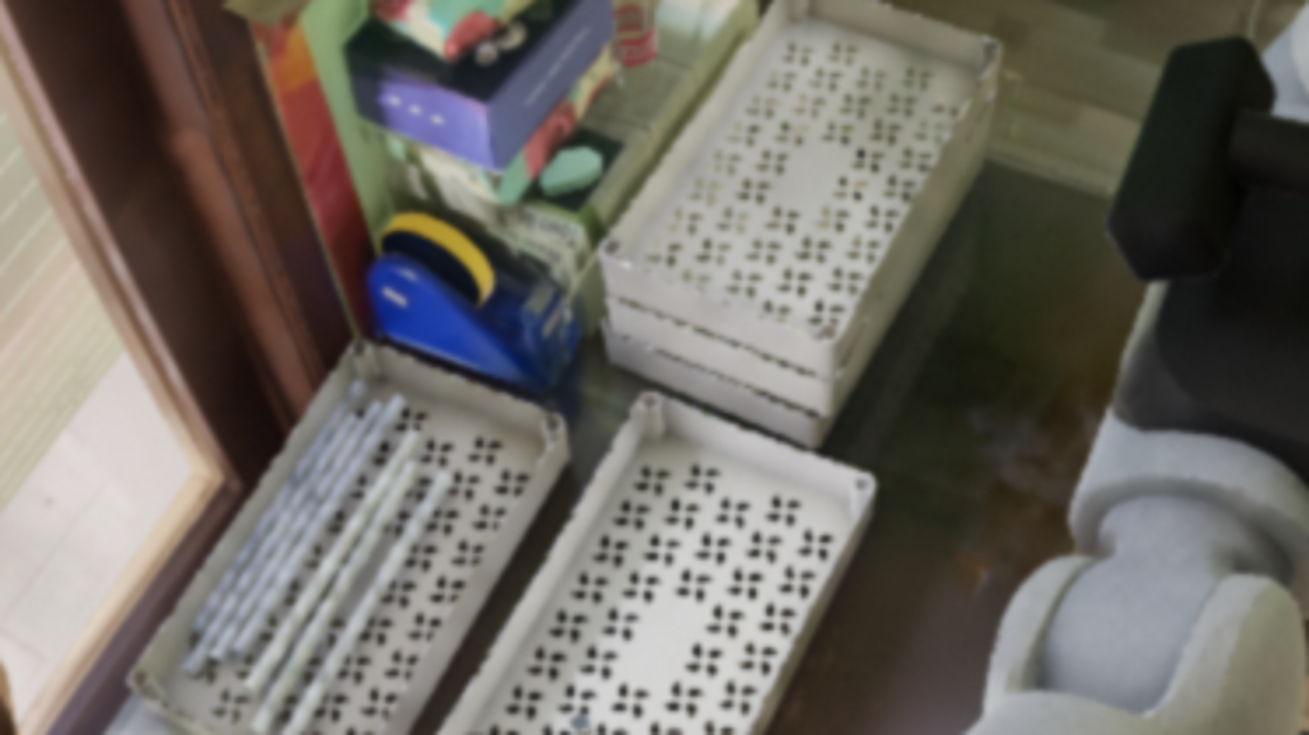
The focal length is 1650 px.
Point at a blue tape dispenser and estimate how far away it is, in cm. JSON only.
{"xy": [516, 323], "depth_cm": 137.9}
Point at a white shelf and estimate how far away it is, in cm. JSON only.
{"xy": [670, 428], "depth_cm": 132.9}
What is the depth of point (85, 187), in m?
1.10
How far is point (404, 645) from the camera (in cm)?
121.0
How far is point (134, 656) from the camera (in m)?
1.34
